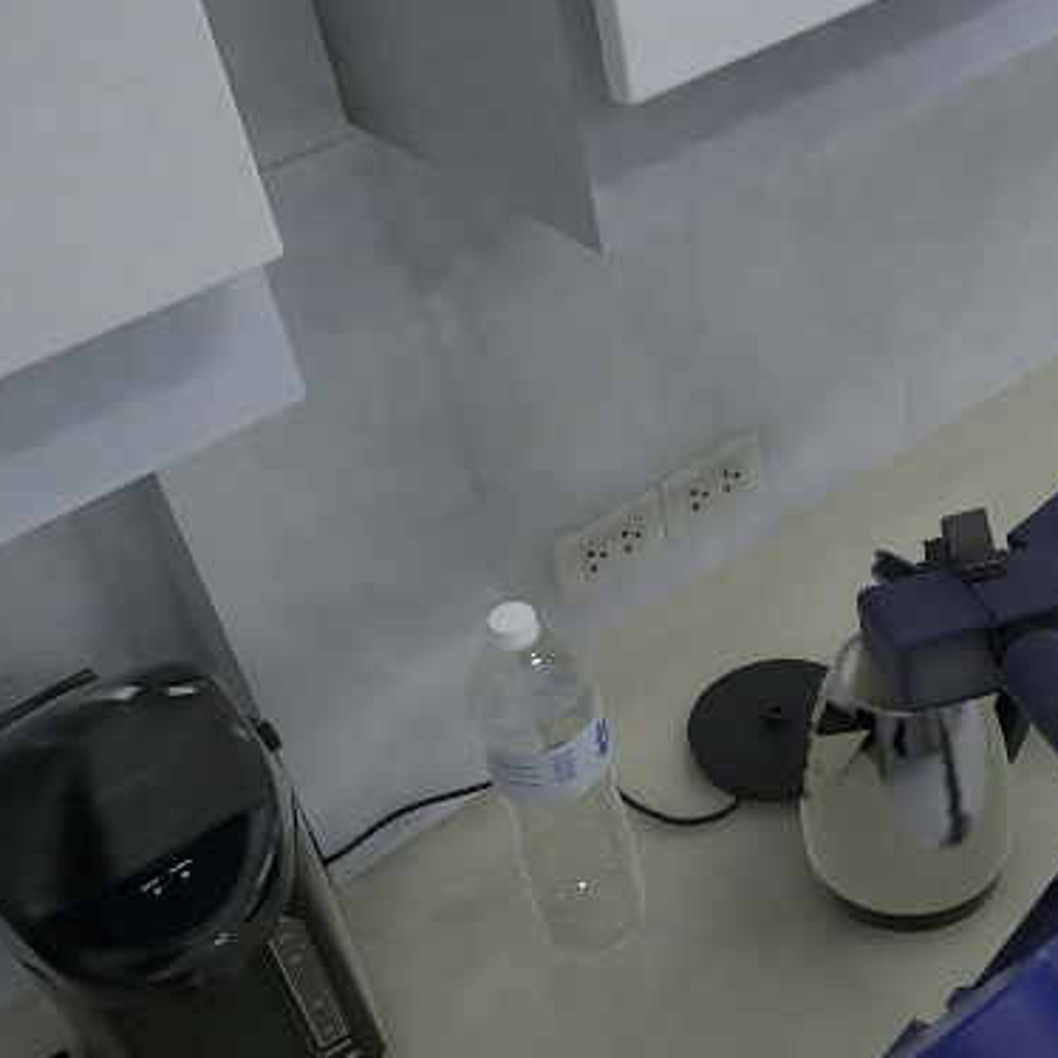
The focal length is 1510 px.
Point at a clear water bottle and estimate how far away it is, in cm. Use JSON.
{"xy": [570, 838], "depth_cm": 105.9}
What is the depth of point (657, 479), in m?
1.39
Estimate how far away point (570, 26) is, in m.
0.70
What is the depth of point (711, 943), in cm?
115.1
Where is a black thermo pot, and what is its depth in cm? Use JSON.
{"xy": [103, 872], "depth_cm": 88.2}
